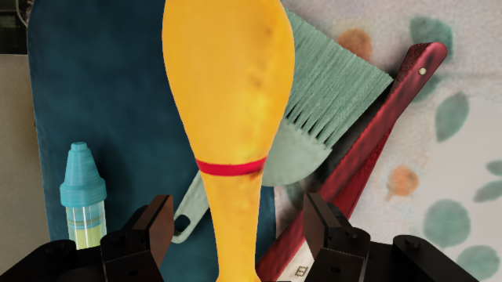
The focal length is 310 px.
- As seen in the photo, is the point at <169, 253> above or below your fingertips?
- In the photo, the point at <169, 253> is below the fingertips.
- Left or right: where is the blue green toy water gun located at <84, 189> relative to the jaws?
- Going by the photo, left.
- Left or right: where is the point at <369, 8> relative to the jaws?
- Going by the photo, right.
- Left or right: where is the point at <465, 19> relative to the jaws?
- Going by the photo, right.
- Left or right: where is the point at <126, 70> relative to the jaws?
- Going by the photo, left.
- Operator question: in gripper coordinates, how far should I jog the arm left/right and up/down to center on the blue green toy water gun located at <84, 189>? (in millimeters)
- The gripper should go 113 millimeters to the left and 15 millimeters down.
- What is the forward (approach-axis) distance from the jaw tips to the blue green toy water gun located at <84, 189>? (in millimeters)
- Something like 73 millimeters.
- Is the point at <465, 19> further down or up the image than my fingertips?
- The point at <465, 19> is further up in the image.
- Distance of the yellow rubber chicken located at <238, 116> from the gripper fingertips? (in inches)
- Looks like 1.9 inches.
